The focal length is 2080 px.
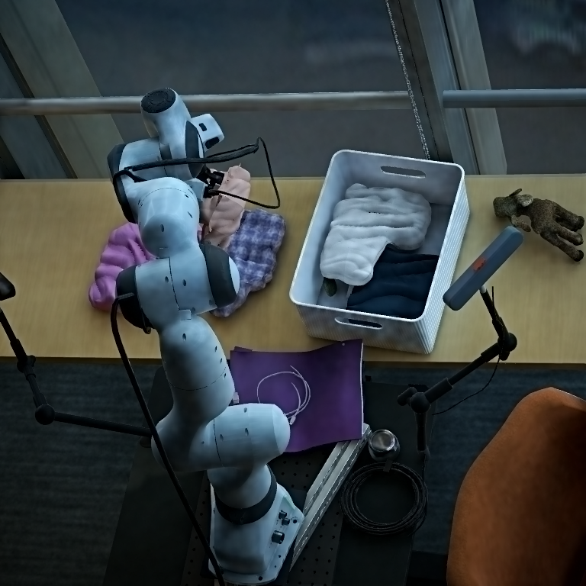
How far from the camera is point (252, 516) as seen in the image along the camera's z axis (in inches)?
156.23

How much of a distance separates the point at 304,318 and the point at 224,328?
0.22m

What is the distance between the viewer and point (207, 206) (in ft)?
13.79

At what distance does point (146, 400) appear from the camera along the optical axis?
17.212 ft

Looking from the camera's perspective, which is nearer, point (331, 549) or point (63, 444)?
point (331, 549)

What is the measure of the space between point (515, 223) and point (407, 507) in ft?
2.13

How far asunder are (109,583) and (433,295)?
87.3 cm

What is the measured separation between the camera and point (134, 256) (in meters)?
4.51

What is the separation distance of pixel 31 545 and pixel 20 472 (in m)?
0.20

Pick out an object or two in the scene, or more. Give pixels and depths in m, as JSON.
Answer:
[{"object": "small jar", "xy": [381, 449], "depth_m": 4.142}, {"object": "white cloth", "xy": [350, 252], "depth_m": 4.322}, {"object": "purple sheet", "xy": [344, 400], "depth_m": 4.196}, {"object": "brown plush toy", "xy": [566, 223], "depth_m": 4.348}]

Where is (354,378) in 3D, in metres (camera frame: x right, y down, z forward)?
(0.125, 0.172, 4.218)

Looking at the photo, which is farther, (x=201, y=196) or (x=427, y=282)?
(x=427, y=282)

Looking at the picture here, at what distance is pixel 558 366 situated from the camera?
4232mm

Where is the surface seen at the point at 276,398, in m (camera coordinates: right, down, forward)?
(-0.034, 0.216, 4.256)

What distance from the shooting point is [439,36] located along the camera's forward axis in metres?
4.33

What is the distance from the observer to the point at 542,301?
429.8 centimetres

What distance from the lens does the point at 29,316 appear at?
4537mm

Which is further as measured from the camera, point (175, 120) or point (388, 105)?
point (388, 105)
